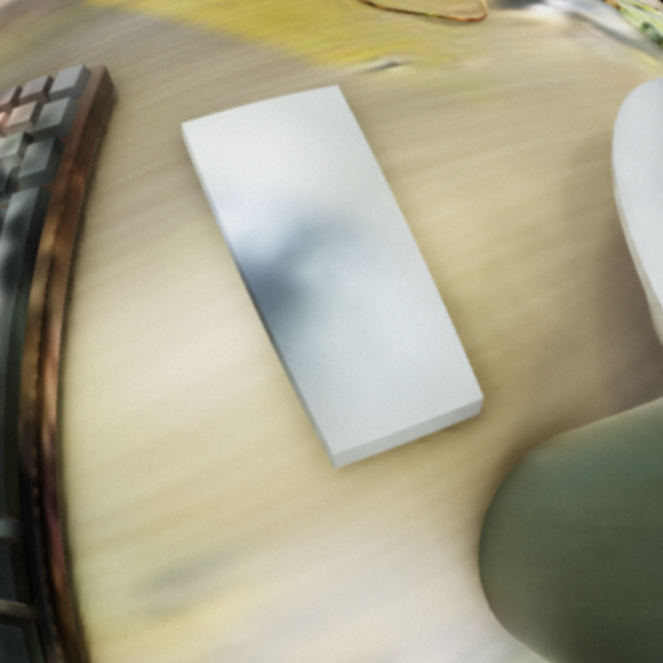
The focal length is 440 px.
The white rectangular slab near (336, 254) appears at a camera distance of 0.135 m.
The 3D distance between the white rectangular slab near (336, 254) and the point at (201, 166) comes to 0.064 m.
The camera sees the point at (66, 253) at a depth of 0.137 m.
